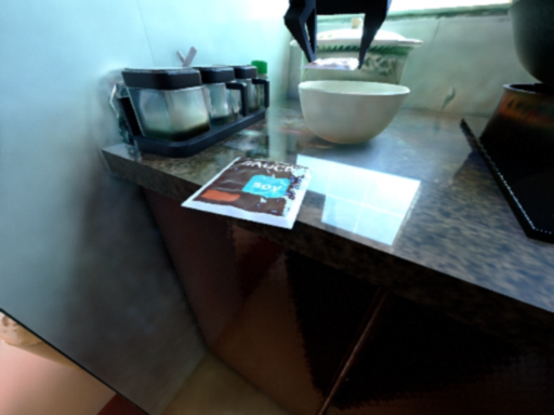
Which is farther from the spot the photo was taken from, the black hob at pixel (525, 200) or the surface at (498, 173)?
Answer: The surface at (498, 173) sits farther back.
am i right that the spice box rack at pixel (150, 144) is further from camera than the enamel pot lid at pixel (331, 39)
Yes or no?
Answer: no
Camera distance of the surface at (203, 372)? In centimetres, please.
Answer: That's 72.2cm.
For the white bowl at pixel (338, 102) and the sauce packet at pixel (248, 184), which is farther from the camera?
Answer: The white bowl is the farther one.
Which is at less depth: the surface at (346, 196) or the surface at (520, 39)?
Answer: The surface at (346, 196) is closer to the camera.
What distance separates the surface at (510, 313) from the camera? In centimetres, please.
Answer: Looks like 12.9cm.
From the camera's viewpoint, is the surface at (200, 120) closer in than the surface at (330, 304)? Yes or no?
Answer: no
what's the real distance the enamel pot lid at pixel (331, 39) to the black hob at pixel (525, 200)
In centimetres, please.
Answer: Close to 35.0cm.
